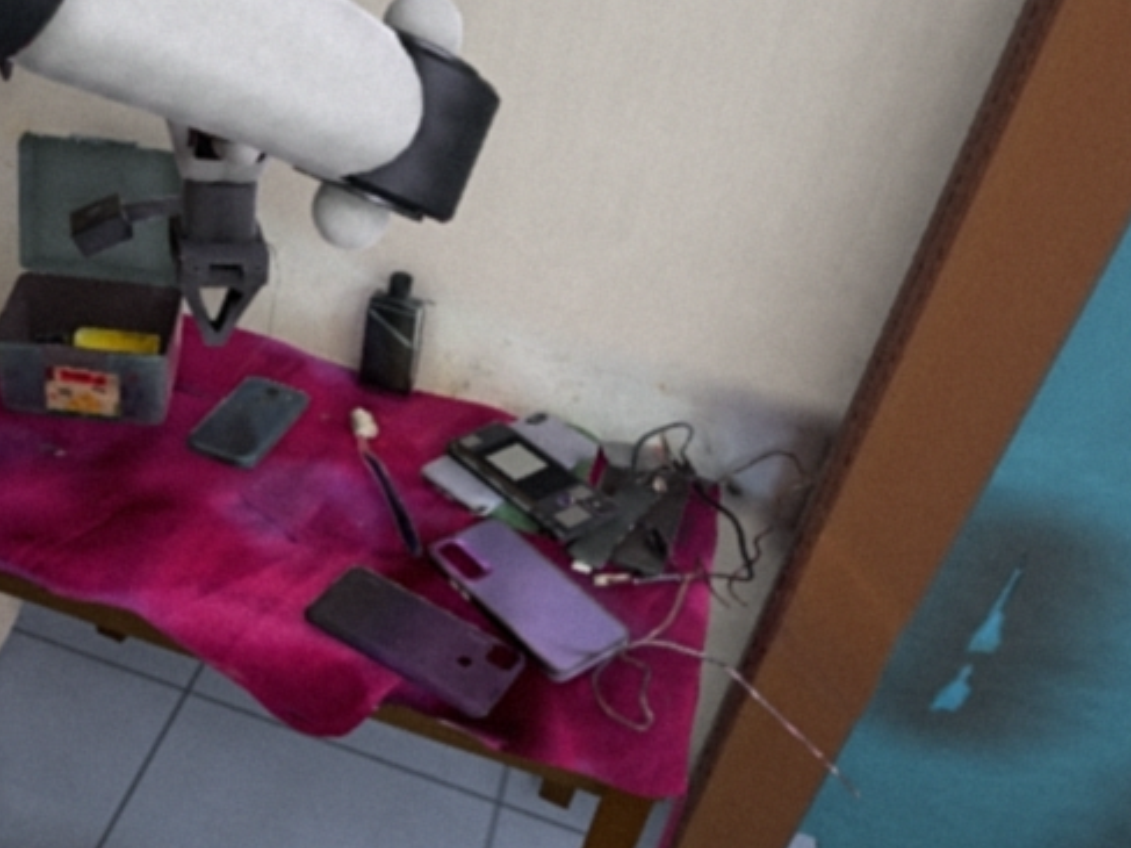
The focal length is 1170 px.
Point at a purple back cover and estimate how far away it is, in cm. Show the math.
Position in the image: (370, 600)
Edges: (325, 589), (505, 689)
Span in the image = √((505 - 325)² + (689 - 589)²) = 206 px
Actual span ≈ 15.6 cm
Depth = focal length × actual span / span in the image = 1170 × 15.6 / 206 = 88.6 cm
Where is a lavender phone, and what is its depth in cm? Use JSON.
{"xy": [539, 616], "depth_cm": 88.7}
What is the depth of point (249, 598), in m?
0.871
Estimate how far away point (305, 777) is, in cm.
129.4
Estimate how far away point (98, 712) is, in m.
1.321
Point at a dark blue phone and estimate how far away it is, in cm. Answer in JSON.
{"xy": [247, 440], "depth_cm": 100.7}
